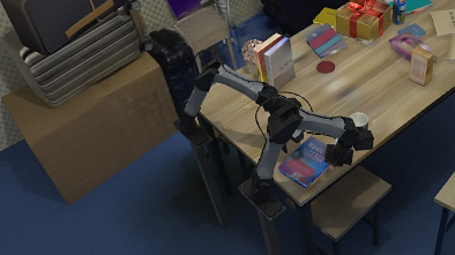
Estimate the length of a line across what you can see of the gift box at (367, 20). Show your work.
Physical span ~ 26.3 cm
Edge pixels: (339, 10), (387, 28)
Span in pixels = sqrt((387 - 339)**2 + (28 - 10)**2) = 51 px
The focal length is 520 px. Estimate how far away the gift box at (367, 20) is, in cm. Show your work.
Distance = focal length * physical span / span in pixels = 520 * 26.3 / 51 = 268.2 cm
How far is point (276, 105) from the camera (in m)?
1.973
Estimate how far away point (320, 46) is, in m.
2.572
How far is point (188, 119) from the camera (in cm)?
218.9
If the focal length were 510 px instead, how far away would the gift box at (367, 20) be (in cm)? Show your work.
Distance = focal length * physical span / span in pixels = 510 * 26.3 / 51 = 263.0 cm
